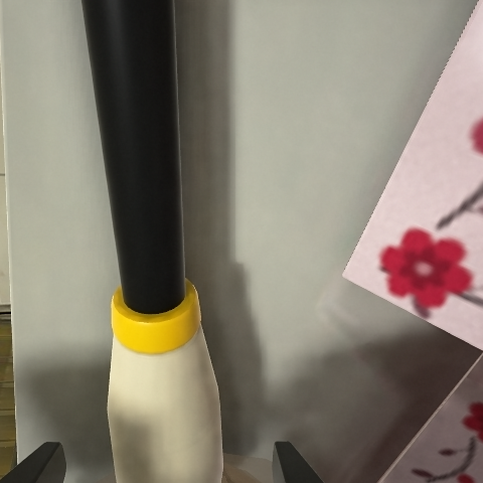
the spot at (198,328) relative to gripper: Right 0.8 centimeters; up 3.4 centimeters; forward 0.5 centimeters.
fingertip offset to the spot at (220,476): Right 1.4 centimeters; down 2.1 centimeters; forward 0.8 centimeters.
